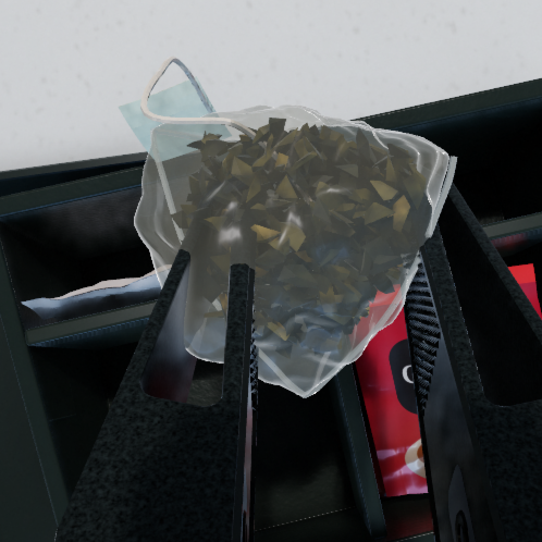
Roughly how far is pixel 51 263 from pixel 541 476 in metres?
0.190

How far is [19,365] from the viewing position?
7.79 inches

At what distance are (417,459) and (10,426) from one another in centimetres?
14.2

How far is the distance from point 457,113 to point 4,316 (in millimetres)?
127

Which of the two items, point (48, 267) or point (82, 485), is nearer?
point (82, 485)

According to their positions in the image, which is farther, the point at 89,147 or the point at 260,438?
the point at 89,147

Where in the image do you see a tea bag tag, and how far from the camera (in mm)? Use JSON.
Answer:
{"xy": [175, 100], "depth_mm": 167}

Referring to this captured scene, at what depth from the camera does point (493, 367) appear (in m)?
0.103

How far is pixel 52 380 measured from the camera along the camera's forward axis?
8.34 inches

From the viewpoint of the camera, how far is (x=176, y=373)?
0.328 feet

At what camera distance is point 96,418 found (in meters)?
0.249

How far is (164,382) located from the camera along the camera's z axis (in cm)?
9.4

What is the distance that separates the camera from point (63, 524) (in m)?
0.069

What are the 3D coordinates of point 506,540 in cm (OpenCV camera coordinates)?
(2.1, 2.4, 6.7)

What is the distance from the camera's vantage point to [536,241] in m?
0.233

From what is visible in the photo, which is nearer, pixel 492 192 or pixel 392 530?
pixel 392 530

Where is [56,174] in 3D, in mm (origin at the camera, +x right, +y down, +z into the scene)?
(-75, -34, 268)

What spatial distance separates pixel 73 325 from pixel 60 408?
30mm
